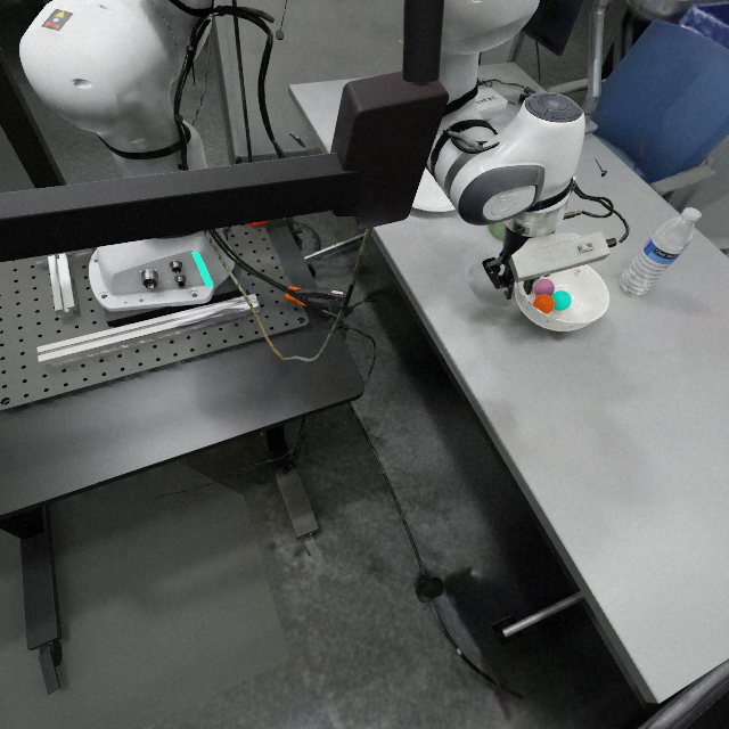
Give me the range from the camera to the surface at [614, 133]. Answer in metres. Round it.
=> 1.7m.
Need the closer of the surface at [514, 104] and the clear water bottle @ [680, 234] to the camera.
=> The clear water bottle @ [680, 234].
Need depth of the surface at [697, 148] from the camera. Answer in metres. Round it.
=> 1.5m.
